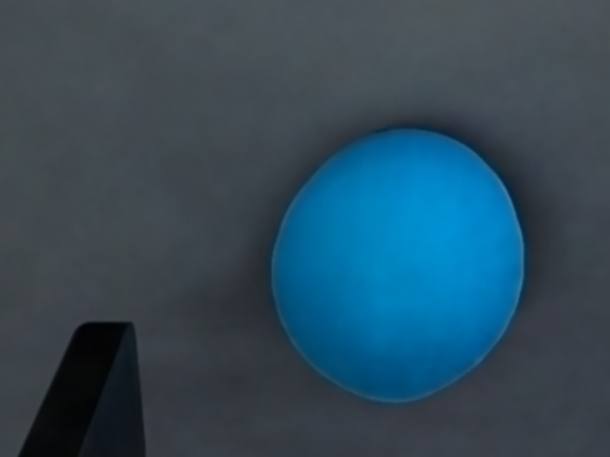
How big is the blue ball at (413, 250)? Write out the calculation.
Physical span: about 3.4 cm
Opposite edges: (305, 359), (493, 171)
Span in pixels = sqrt((493 - 305)^2 + (359 - 171)^2) = 266 px
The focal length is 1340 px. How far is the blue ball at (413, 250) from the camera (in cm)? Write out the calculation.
Depth = focal length * physical span / span in pixels = 1340 * 3.4 / 266 = 17.1 cm
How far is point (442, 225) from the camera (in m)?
0.160
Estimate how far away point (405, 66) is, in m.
0.173
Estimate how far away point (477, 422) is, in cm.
21.3
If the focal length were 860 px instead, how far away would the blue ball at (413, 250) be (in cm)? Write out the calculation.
Depth = focal length * physical span / span in pixels = 860 * 3.4 / 266 = 11.0 cm
